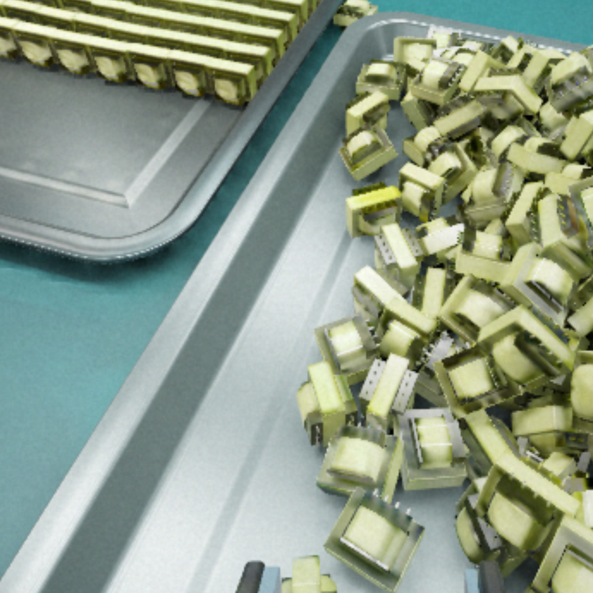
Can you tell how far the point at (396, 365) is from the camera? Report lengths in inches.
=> 9.4 inches
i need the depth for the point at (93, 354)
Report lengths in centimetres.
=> 27.9 centimetres
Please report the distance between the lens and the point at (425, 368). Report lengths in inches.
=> 9.3 inches
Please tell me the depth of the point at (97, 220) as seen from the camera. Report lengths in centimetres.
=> 32.1 centimetres
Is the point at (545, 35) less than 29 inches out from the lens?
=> Yes
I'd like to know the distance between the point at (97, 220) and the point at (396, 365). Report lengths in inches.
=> 6.6 inches
